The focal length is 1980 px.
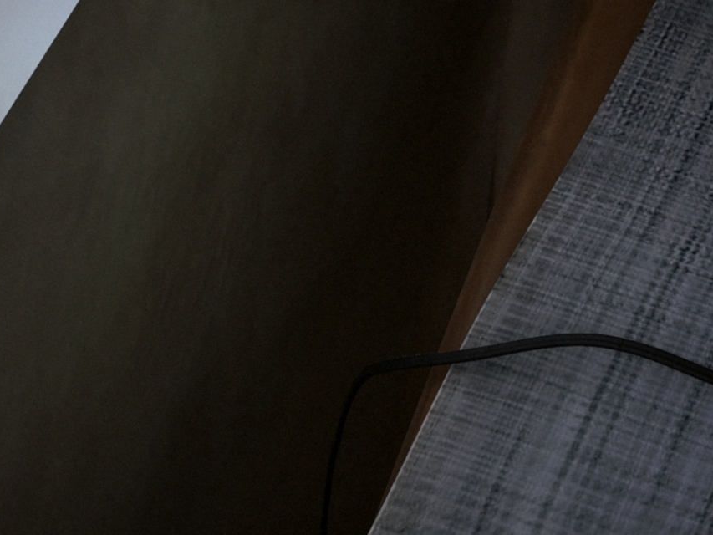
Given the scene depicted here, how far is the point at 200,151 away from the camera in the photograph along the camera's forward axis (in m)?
0.536

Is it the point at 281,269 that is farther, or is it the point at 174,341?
the point at 281,269

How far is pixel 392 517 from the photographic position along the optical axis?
47.3cm

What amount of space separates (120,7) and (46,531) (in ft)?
0.438

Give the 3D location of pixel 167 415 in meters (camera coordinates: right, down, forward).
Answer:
(-0.054, 0.042, 0.566)

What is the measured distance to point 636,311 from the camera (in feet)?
1.678

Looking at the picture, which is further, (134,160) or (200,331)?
(200,331)

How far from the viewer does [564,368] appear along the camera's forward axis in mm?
500

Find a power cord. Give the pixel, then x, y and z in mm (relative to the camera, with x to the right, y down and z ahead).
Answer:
[688, 364], at (79, 23, 471)

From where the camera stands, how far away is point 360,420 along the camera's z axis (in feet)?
2.684

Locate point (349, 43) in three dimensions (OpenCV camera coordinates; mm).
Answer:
(-2, -74, 655)

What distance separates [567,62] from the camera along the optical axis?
574 millimetres

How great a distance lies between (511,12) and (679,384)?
1.445ft

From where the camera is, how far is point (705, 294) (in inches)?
20.26

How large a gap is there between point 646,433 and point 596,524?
0.030m

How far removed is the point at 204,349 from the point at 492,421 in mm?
123

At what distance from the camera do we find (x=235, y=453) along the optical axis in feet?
2.118

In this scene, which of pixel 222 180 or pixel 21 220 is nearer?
pixel 21 220
